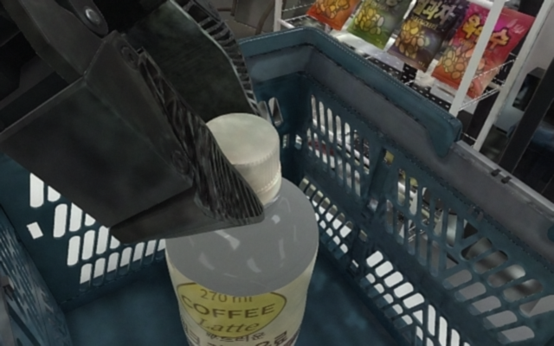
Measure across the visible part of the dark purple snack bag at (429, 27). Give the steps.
True size ≈ 13.0 cm
Opposite edges: (408, 14), (445, 38)
Size in the image = √((445 - 408)² + (38 - 14)²) = 44 px
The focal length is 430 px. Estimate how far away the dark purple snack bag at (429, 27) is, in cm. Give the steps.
Distance = focal length · true size / size in the image = 430 · 13.0 / 44 = 127.0 cm
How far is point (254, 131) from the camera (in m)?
0.147
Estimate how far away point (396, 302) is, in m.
0.406
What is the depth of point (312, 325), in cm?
43.8
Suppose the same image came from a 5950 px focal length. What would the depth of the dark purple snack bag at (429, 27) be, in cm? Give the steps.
Distance = focal length · true size / size in the image = 5950 · 13.0 / 44 = 1758.0 cm
